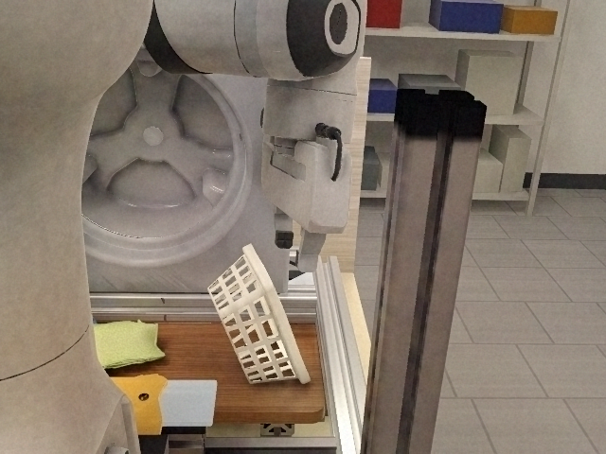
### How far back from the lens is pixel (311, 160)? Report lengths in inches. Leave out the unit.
21.4

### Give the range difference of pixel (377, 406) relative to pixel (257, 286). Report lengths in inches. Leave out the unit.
-14.3

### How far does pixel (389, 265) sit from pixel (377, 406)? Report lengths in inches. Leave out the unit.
3.7

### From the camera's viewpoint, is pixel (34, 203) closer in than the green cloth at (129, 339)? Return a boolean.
True

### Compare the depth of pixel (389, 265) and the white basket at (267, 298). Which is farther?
white basket at (267, 298)

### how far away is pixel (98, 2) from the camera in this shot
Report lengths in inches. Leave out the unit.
8.6

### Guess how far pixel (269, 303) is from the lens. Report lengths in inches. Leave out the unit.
26.0

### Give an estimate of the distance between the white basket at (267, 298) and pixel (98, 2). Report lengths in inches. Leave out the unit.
18.3

